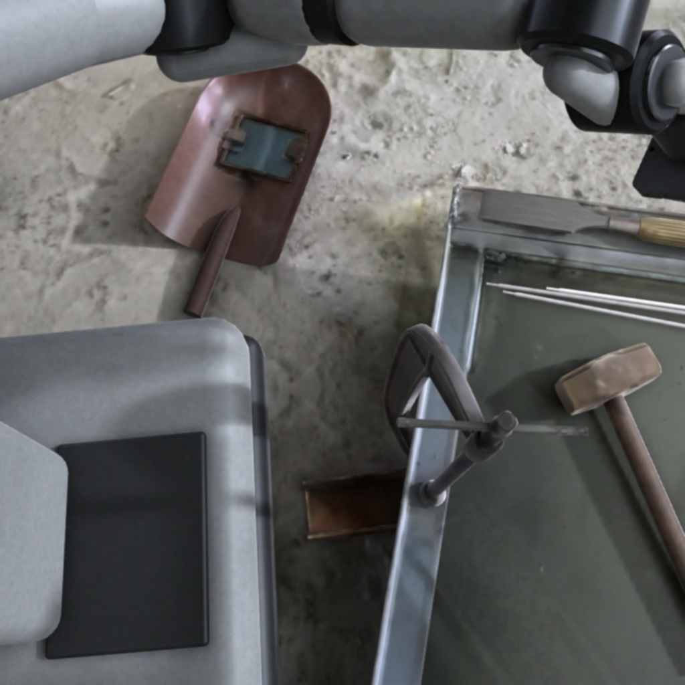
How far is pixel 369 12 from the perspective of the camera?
0.47 metres

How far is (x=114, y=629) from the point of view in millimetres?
710

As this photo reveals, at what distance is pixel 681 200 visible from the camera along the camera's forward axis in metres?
0.57

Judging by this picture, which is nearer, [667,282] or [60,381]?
[60,381]

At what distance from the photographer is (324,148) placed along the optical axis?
3.729 ft

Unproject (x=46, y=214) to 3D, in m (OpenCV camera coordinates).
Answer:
(-0.425, -0.184, 1.124)

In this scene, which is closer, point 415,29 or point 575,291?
point 415,29

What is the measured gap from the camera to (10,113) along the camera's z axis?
1.19 m

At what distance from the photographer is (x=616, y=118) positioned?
453 mm

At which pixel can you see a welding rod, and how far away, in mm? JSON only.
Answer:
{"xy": [589, 298], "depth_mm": 883}

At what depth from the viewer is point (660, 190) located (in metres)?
0.54

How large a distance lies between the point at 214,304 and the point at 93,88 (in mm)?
424

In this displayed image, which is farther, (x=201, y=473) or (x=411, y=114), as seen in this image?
(x=411, y=114)

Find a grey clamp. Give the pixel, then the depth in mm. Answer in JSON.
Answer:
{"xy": [417, 341], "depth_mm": 668}

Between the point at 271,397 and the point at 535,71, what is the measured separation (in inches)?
24.69

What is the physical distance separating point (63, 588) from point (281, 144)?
2.222 ft

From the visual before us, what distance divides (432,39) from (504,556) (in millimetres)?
542

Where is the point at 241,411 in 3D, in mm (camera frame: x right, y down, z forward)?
(-104, 71, 805)

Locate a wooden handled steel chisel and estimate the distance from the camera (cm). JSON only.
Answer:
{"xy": [491, 208], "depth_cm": 87.4}

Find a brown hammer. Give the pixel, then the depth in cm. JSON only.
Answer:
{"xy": [635, 361], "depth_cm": 81.9}

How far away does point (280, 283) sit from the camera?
3.483ft
